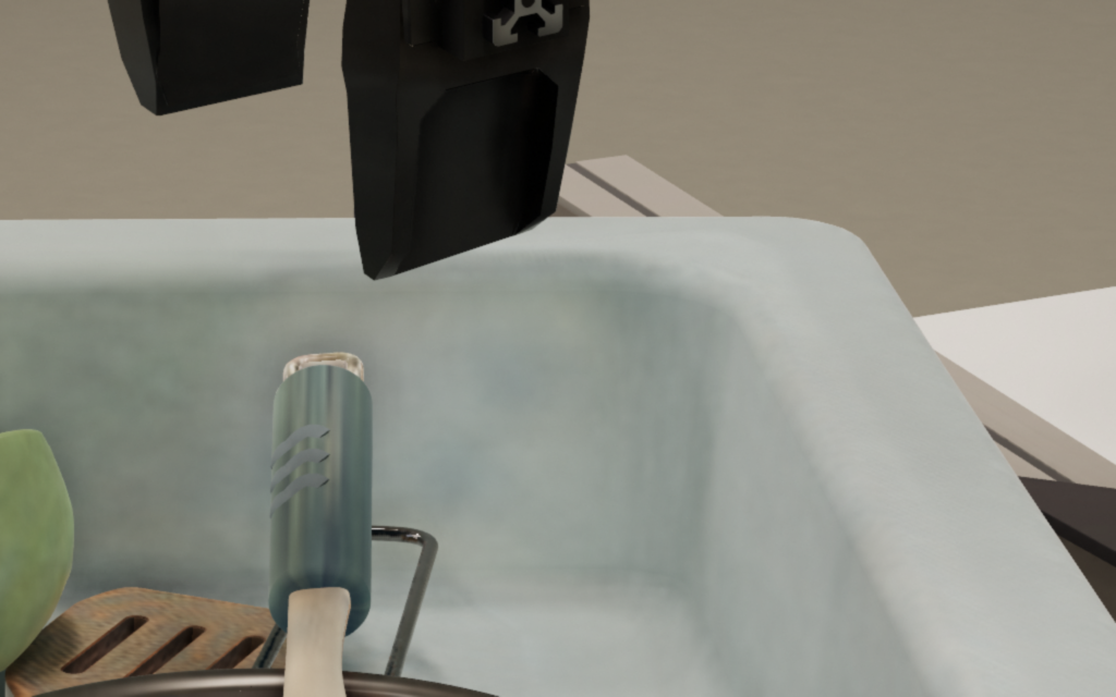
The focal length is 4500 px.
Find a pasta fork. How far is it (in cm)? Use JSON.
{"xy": [327, 491], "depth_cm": 64.3}
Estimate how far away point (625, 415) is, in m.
0.72
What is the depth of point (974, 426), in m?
0.64
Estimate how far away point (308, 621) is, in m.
0.62
